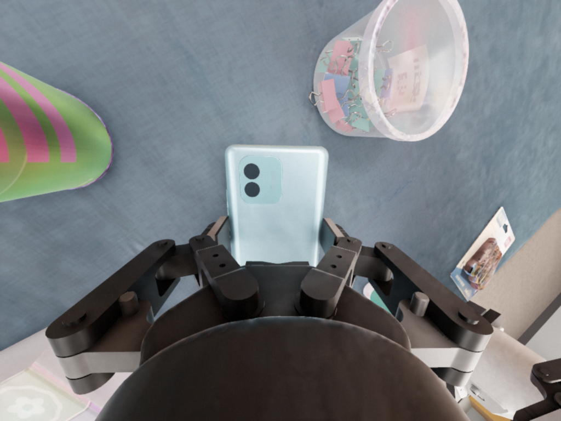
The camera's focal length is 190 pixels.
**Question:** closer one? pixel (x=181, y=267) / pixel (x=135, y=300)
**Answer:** pixel (x=135, y=300)

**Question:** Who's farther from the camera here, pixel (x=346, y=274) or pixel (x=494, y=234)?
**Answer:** pixel (x=494, y=234)

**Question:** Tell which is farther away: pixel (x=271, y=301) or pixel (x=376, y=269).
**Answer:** pixel (x=376, y=269)

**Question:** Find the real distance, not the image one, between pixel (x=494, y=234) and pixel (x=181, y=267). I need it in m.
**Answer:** 0.551m

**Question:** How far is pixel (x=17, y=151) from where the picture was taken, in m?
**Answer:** 0.074m

